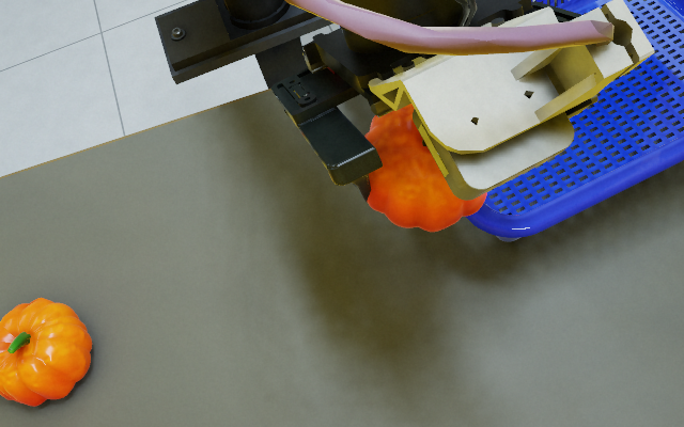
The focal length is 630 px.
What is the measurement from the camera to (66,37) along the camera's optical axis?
1848 mm

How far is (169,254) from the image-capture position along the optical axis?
54.9cm

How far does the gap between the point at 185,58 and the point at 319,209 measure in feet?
0.739

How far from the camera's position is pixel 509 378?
452 millimetres

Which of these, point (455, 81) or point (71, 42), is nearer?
point (455, 81)

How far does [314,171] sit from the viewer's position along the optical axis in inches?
22.34

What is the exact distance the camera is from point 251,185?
1.874ft

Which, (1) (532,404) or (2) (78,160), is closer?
(1) (532,404)

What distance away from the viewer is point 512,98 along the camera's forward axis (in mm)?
207

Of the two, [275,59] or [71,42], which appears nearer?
[275,59]

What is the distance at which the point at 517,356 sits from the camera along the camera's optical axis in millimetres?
459

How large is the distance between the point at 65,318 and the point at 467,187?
0.395 meters

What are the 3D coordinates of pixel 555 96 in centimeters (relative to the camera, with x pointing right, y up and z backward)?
(7.0, 3.8, -20.7)

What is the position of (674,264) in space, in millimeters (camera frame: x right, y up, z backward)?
(248, -38, -473)

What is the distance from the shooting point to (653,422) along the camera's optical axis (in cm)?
42.3

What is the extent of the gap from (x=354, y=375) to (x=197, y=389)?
0.398 ft

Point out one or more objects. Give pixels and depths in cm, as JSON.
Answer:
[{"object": "blue plastic basket", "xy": [587, 198], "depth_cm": 40.3}, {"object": "orange pumpkin", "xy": [52, 352], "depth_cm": 47.4}]

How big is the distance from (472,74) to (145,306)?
1.310ft
